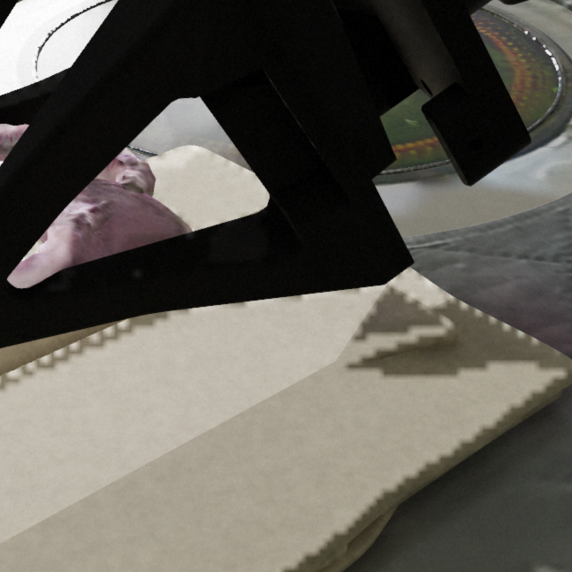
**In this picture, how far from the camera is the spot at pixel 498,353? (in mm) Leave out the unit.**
297

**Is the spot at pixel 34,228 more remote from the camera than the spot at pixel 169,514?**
no

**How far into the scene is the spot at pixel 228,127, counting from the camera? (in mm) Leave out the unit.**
187

